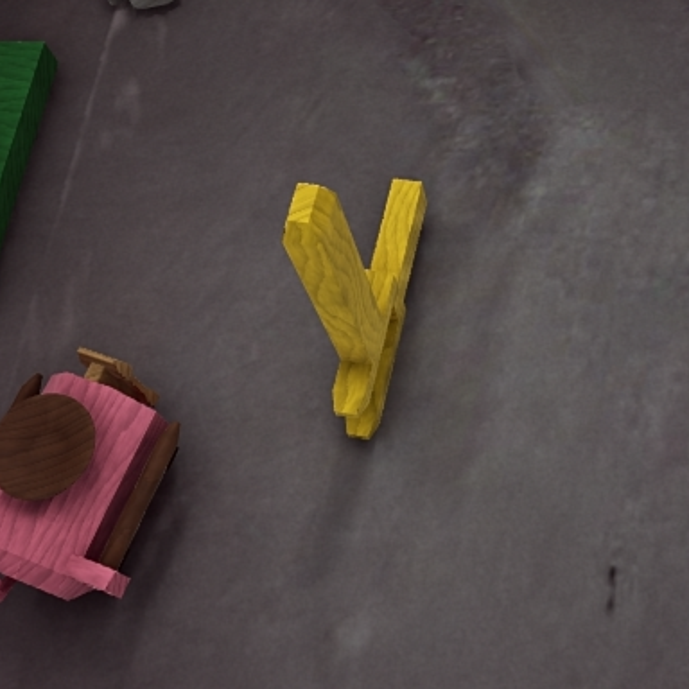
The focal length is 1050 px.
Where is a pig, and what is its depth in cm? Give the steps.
Position in the image: (51, 451)
Endpoints: (27, 584), (111, 359)
Span in the image = √((111 - 27)² + (584 - 359)²) = 240 px
Real span ≈ 8.0 cm
Depth = focal length · real span / span in the image = 1050 · 8.0 / 240 = 35.0 cm
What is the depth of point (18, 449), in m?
0.355
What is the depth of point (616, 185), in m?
0.429
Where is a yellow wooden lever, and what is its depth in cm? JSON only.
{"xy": [363, 332], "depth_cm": 35.5}
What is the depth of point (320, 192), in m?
0.295
